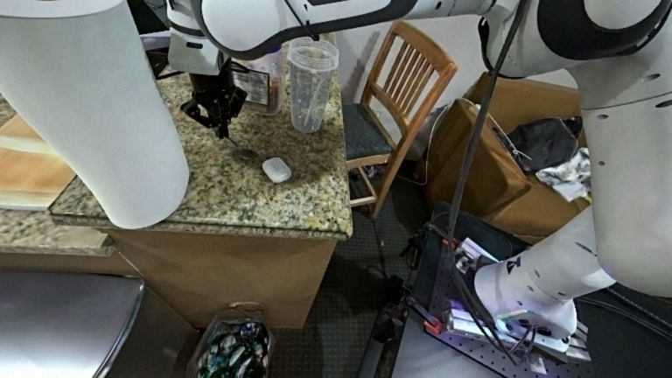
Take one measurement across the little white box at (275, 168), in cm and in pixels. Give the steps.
True size ~ 5.8 cm
Edges: (268, 159), (285, 180)
Size in pixels = sqrt((285 - 268)**2 + (180 - 159)**2) = 27 px
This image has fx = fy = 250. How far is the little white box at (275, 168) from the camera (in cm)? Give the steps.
Distance = focal length * true size / size in pixels = 250 * 5.8 / 27 = 53.7 cm
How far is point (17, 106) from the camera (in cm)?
26.7
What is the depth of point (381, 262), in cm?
151.8
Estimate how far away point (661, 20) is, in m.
0.26
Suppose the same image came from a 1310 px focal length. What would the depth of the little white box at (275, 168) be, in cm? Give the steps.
Distance = focal length * true size / size in pixels = 1310 * 5.8 / 27 = 281.4 cm
